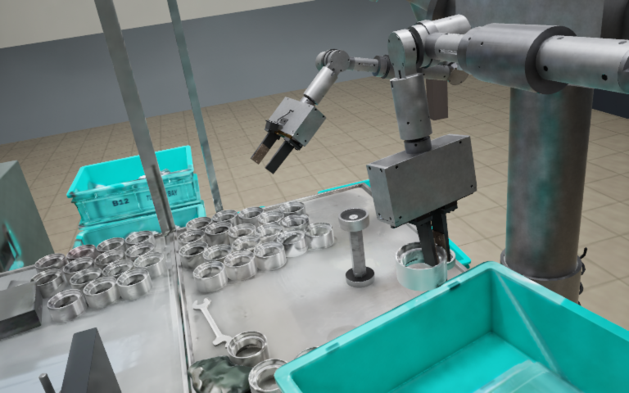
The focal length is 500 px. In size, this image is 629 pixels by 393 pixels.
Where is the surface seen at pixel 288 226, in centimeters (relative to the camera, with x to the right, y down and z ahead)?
(-6.8, 7.8, 130.4)

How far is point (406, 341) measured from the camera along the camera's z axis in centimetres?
78.8

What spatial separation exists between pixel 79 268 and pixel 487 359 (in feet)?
3.32

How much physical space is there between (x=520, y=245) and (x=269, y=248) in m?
0.58

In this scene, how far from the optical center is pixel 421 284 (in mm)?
695

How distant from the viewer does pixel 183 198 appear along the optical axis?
1.82 meters

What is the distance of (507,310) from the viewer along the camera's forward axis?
0.83 metres

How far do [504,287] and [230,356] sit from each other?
486 mm

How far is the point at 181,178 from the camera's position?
5.858 ft

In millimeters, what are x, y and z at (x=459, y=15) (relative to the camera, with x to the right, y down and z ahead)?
(187, -234, 645)

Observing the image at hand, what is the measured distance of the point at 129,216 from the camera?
5.820 feet

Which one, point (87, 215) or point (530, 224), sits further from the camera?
point (87, 215)

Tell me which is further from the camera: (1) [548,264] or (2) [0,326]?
(2) [0,326]

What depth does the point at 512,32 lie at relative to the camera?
46.3 cm

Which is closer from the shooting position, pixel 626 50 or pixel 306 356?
pixel 626 50

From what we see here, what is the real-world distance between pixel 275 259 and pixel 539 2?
2.462 ft

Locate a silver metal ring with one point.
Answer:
[434,275]

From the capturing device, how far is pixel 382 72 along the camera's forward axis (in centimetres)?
124.0
